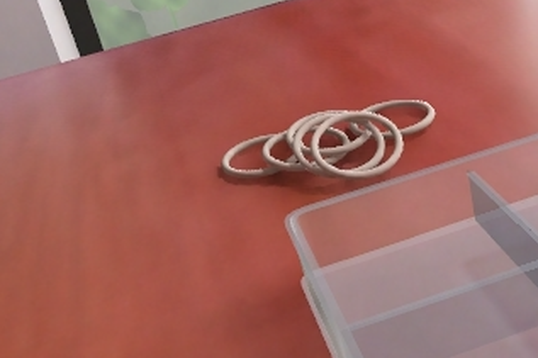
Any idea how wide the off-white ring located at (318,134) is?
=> Edge to edge, the off-white ring located at (318,134) spans 2.0 cm.
